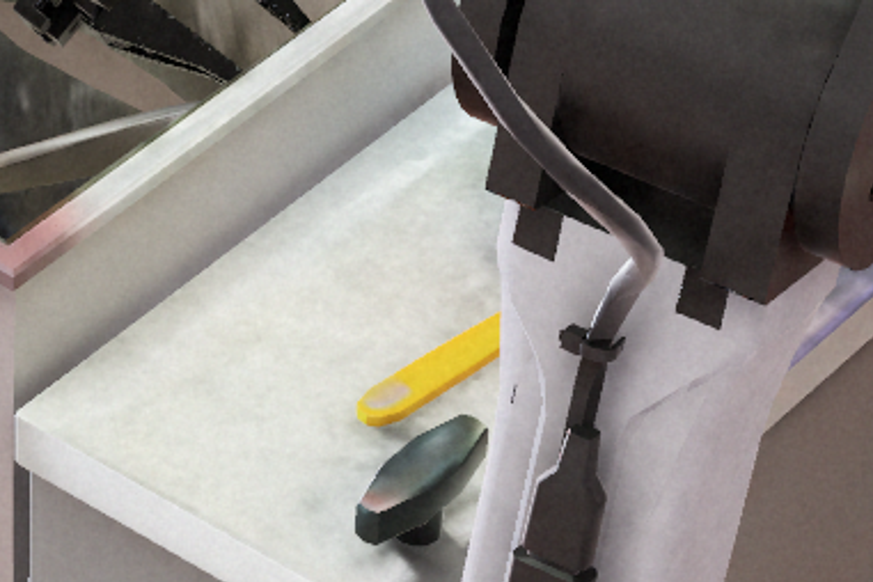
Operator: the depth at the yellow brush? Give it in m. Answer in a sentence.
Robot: The yellow brush sits about 1.36 meters away.
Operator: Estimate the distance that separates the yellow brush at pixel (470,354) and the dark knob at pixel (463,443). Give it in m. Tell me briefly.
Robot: Best guess: 0.08 meters.
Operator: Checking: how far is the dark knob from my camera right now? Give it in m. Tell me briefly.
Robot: About 1.29 meters.
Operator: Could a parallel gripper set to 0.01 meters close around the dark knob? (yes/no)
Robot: no
